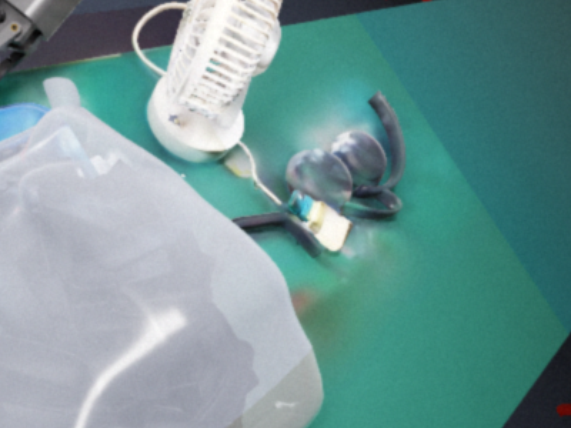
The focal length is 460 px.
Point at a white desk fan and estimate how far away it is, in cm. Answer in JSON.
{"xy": [182, 96], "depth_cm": 42.5}
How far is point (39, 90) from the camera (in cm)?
49.5
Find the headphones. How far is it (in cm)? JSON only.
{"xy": [314, 176], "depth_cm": 59.2}
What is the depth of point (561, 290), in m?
0.814
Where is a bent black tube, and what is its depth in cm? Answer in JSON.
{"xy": [290, 224], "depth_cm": 56.6}
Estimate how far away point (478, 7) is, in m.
1.052
